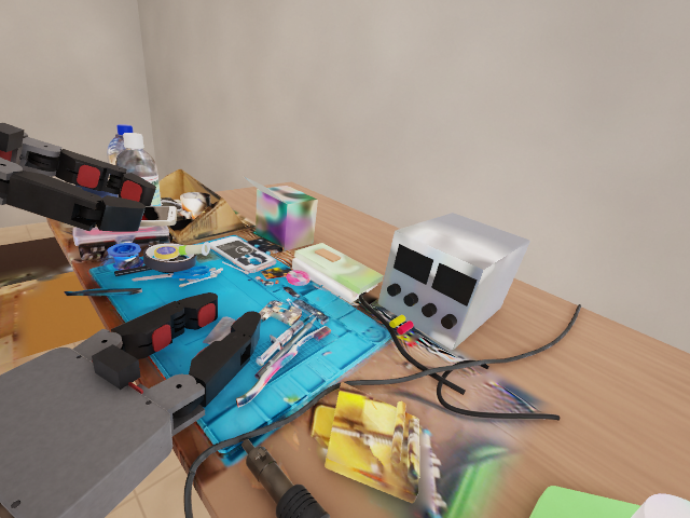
Calculate the distance from the pale green box located at (355, 271) to the blue silicone mat located at (290, 378).
Answer:
26.8 cm
In this picture, how far from the camera is the spot at pixel (336, 385)?
Answer:
43.1 cm
the depth at the blue silicone mat located at (290, 378)?
Answer:
43.5 cm
What depth would a depth sensor at the camera report for the spot at pixel (478, 236)?
Answer:
58.4 cm
Camera distance of the grey power supply located at (474, 276)?
Answer:
48.1 cm
